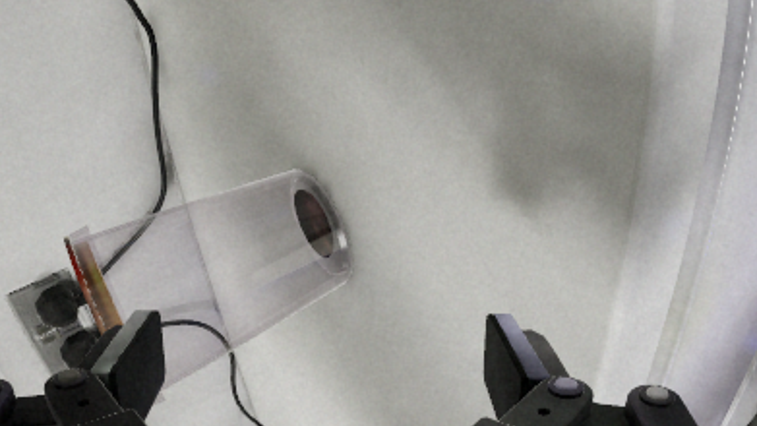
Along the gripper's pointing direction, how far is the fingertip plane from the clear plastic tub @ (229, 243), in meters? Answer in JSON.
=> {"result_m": 0.121}
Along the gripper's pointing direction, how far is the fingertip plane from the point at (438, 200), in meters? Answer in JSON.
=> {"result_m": 0.069}
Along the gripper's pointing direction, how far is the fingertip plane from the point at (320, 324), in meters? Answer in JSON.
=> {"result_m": 0.237}
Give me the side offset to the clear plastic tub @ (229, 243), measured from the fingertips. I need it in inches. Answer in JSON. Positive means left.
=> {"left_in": 2.1}
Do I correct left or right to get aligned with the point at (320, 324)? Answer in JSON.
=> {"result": "left"}
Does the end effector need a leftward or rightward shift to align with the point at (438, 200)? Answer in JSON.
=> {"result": "right"}
